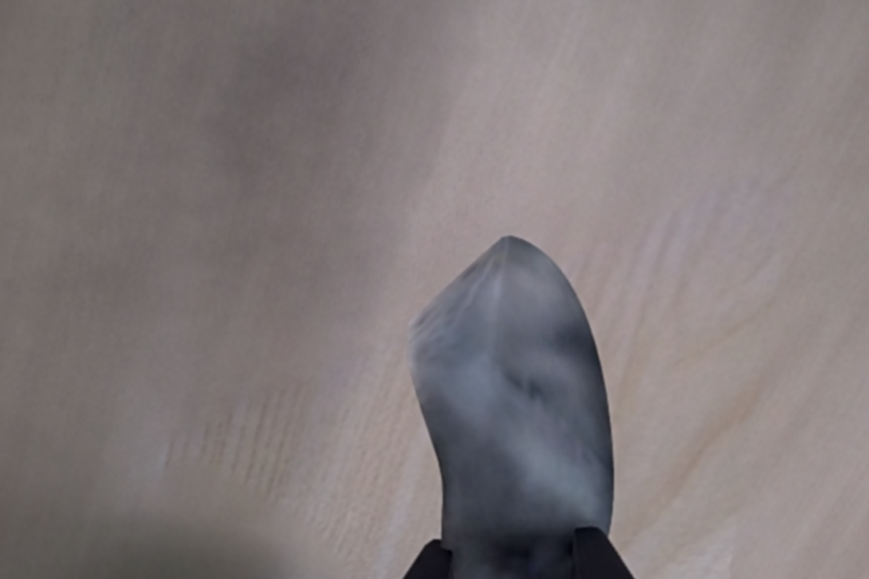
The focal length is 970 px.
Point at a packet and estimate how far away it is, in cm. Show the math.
Location: (515, 542)
Endpoints: (438, 466), (612, 438)
Size in pixels = √((612 − 438)² + (466 − 438)²) = 176 px
Real size ≈ 1.8 cm
Depth = focal length × real size / size in pixels = 970 × 1.8 / 176 = 9.9 cm
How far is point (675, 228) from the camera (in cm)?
17.4
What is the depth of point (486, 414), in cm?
9.9
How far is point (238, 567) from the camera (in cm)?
19.6
